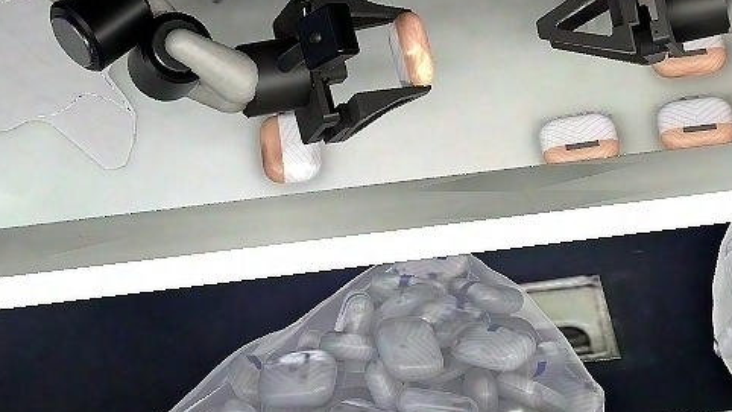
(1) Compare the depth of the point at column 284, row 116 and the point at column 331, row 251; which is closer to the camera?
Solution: the point at column 331, row 251
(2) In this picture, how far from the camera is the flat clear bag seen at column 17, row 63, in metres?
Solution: 4.29 meters
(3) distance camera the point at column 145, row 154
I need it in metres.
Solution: 4.25 meters
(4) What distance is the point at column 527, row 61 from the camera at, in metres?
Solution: 4.30 meters
